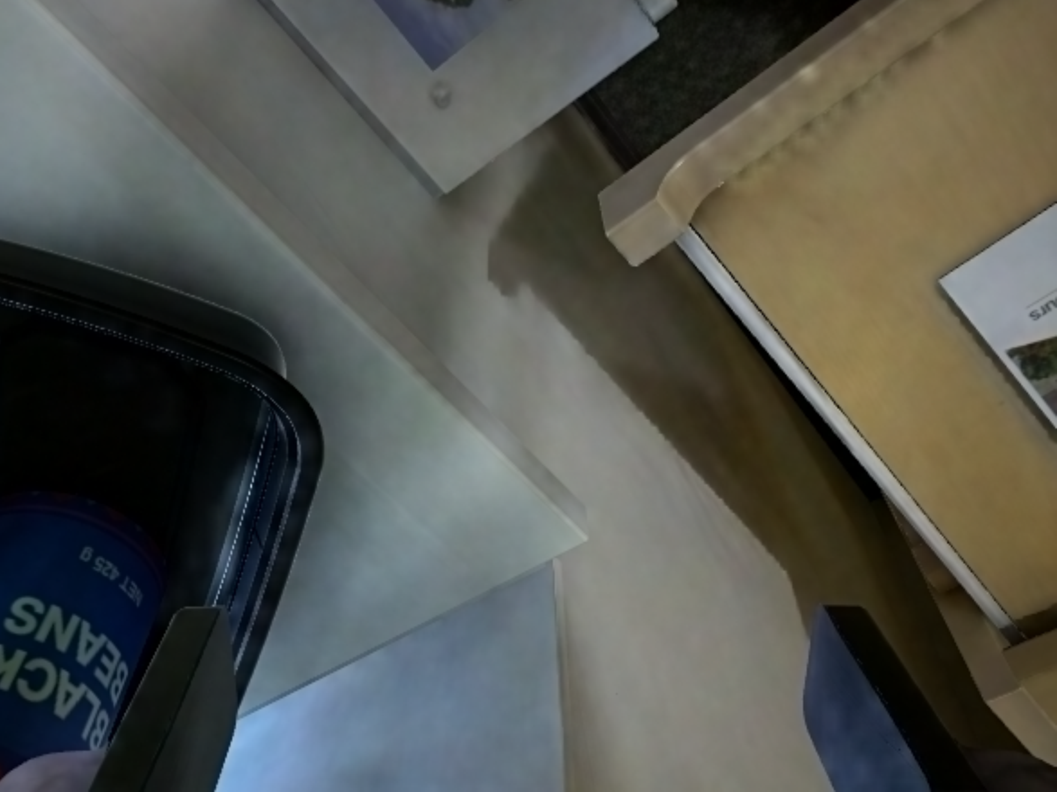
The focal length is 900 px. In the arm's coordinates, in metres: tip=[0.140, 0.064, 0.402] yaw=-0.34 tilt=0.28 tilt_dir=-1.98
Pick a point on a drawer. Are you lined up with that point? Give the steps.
Drawer: at (852, 191)
Going straight down, the gripper lands at: (508, 56)
Gap right in the picture ~ 0.129 m
Gap up in the picture ~ -0.022 m
Picture right, in the arm's axes = (cos(yaw), sin(yaw)) = (cos(-0.34), sin(-0.34)) = (0.943, -0.333)
Picture up, in the arm's axes = (-sin(yaw), cos(yaw)) = (0.333, 0.943)
Move = gap right * picture right + gap up * picture up = 0.129 * (0.943, -0.333) + (-0.022) * (0.333, 0.943) = (0.114, -0.064) m
Target = tip + move = (0.140, 0.064) + (0.114, -0.064) = (0.254, 0.000) m
Length of the move = sqrt(0.114**2 + (-0.064)**2) = 0.131 m
Lined up (within 0.02 m)? 0.131 >= 0.02, so no
